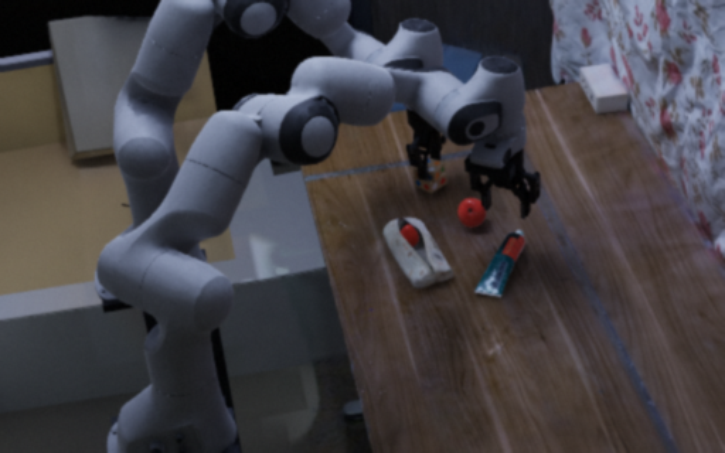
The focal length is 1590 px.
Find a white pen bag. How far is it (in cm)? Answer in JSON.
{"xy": [435, 266], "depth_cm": 306.0}
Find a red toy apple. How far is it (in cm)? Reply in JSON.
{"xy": [472, 211], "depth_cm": 317.9}
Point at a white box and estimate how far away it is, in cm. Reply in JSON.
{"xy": [603, 94], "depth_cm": 349.5}
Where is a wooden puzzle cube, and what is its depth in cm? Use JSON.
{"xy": [436, 173], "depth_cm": 328.8}
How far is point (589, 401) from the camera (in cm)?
275.2
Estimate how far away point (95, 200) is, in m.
4.451
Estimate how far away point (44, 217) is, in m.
4.404
